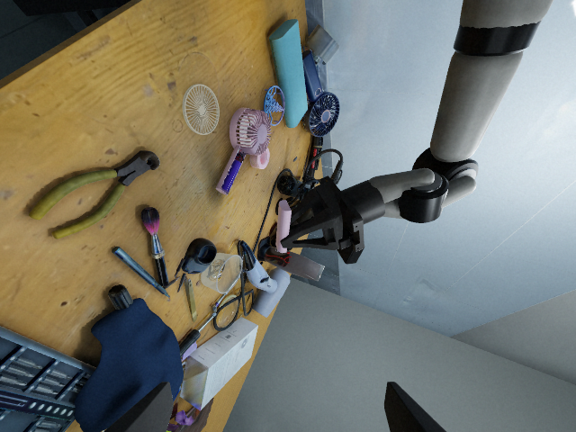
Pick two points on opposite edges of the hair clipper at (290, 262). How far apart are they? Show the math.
Actual span ≈ 13.6 cm
Edge pixels: (265, 252), (321, 274)
Span in the image = √((321 − 265)² + (274 − 252)²) = 60 px
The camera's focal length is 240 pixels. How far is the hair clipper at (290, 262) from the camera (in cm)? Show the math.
Depth = focal length × actual span / span in the image = 240 × 13.6 / 60 = 54.4 cm
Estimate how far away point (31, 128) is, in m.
0.179
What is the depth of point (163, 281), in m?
0.317
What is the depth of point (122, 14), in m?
0.213
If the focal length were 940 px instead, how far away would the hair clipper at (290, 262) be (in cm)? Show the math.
Depth = focal length × actual span / span in the image = 940 × 13.6 / 60 = 213.1 cm
